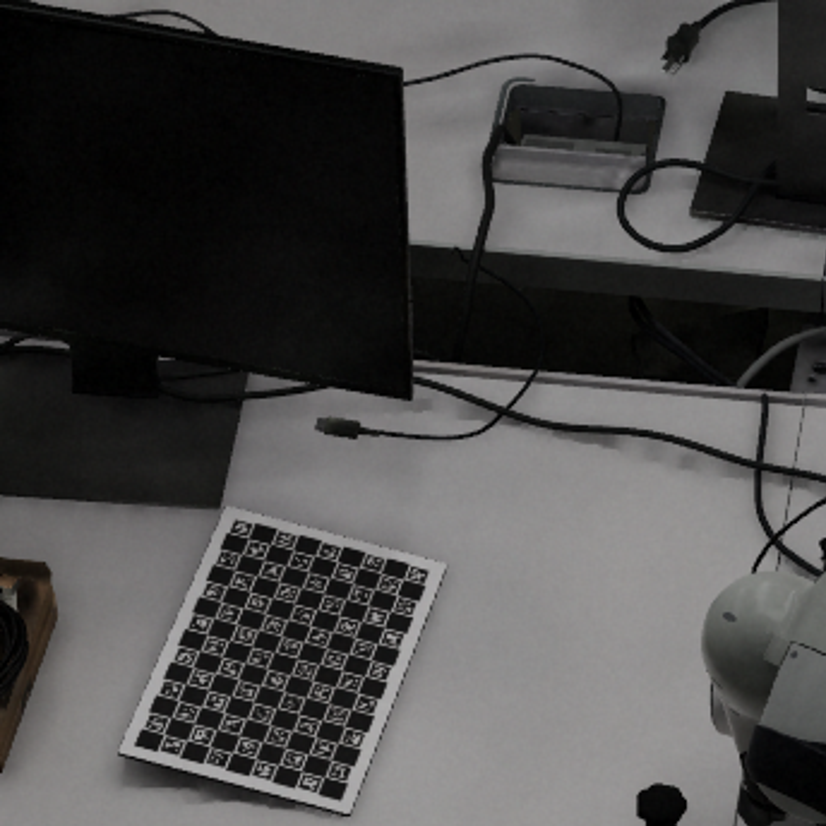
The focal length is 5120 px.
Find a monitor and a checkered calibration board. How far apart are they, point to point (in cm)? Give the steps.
Monitor: at (212, 250), depth ≈ 434.5 cm
Checkered calibration board: at (279, 695), depth ≈ 431.4 cm
Difference across the image ≈ 38.1 cm
Depth difference = 434.5 - 431.4 = 3.1 cm
Distance = √(difference across the image² + depth difference²) = √(38.1² + 3.1²) = 38.2 cm
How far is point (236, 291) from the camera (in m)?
4.368
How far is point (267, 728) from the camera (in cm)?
428.7
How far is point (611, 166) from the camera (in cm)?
482.7
